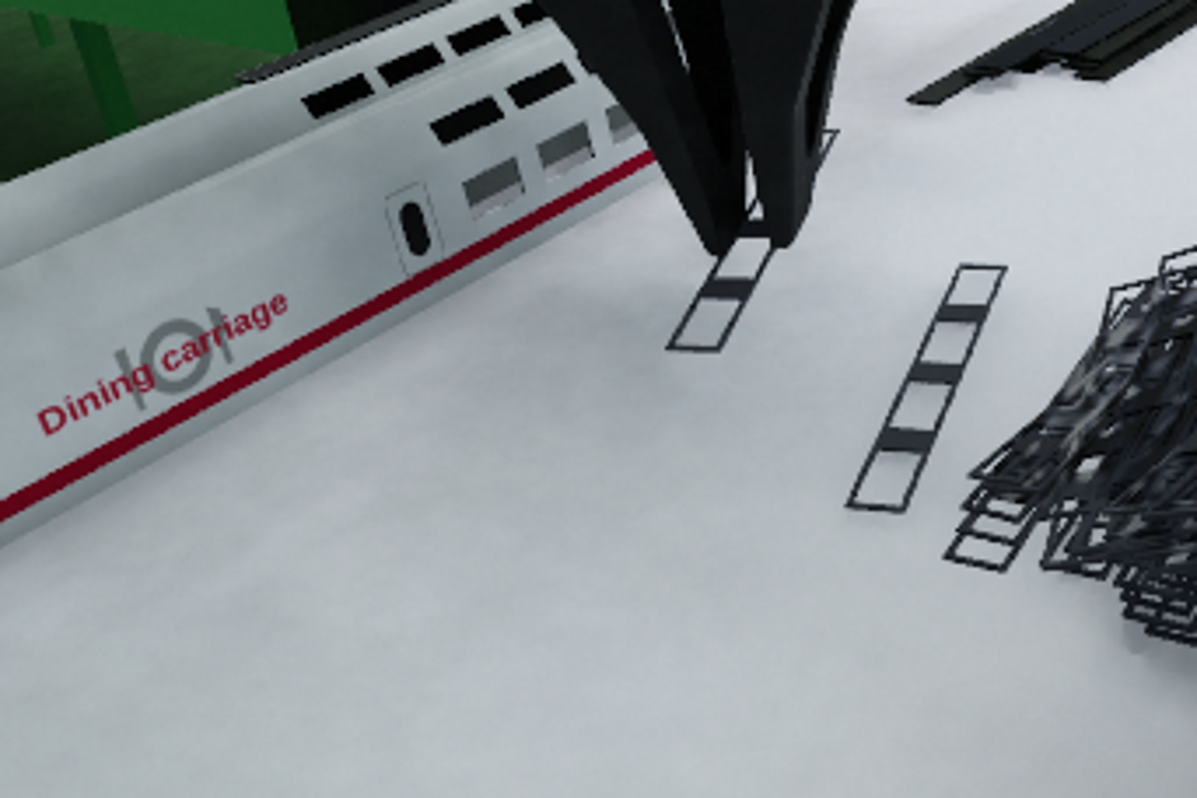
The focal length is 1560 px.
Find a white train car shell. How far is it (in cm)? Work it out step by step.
Position in the image: (92, 316)
Opposite edges: (87, 231), (202, 436)
Apparent size = sqrt((202 - 87)**2 + (436 - 231)**2) = 235 px
Real size ~ 4.3 cm
Distance = focal length * real size / apparent size = 1560 * 4.3 / 235 = 28.5 cm
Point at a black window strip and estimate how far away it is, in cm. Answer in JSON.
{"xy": [747, 285], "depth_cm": 26.6}
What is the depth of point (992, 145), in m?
0.358
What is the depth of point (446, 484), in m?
0.267
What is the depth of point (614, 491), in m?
0.257
